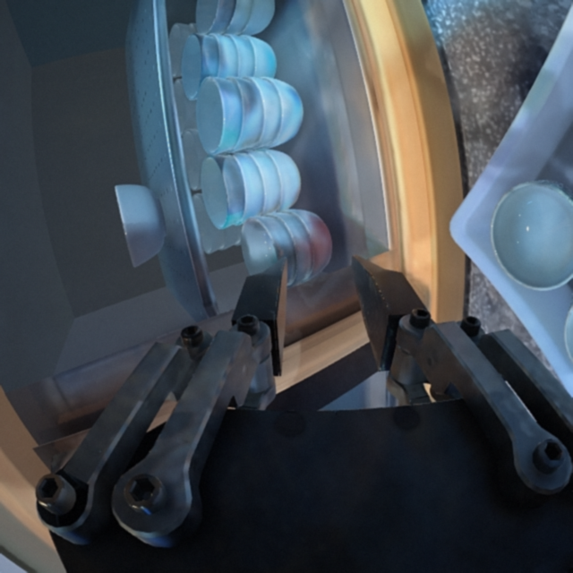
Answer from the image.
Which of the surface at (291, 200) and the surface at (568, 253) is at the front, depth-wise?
Of the surface at (291, 200) and the surface at (568, 253), the one in front from the camera's view is the surface at (568, 253).

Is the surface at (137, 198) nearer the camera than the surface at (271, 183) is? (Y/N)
Y

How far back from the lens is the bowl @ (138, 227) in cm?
Along the camera's viewing axis, the bowl @ (138, 227) is 31.0 cm out.

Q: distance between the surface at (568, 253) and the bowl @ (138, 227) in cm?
The vector from the surface at (568, 253) to the bowl @ (138, 227) has a length of 48.9 cm.

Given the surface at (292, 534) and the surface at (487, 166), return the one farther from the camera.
Of the surface at (292, 534) and the surface at (487, 166), the camera is farther from the surface at (487, 166).

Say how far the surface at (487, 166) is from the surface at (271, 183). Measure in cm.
The distance of the surface at (487, 166) from the surface at (271, 183) is about 28.2 cm.

